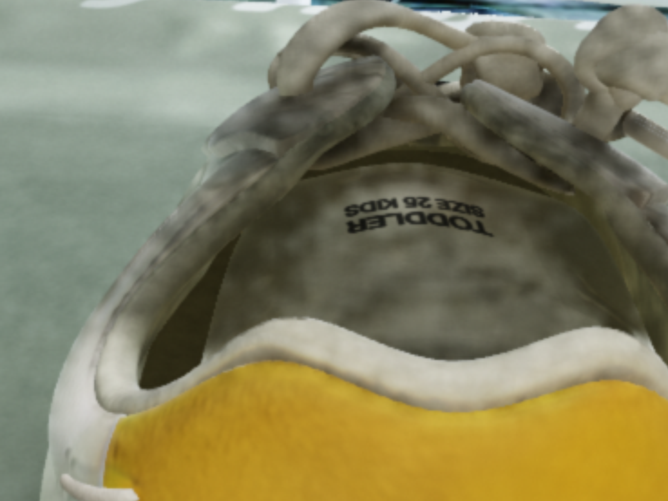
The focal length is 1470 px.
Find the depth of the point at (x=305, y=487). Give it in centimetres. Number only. 9.4
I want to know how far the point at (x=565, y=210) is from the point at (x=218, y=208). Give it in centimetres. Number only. 5.5
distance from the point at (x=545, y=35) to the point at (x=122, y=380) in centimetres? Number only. 22.0
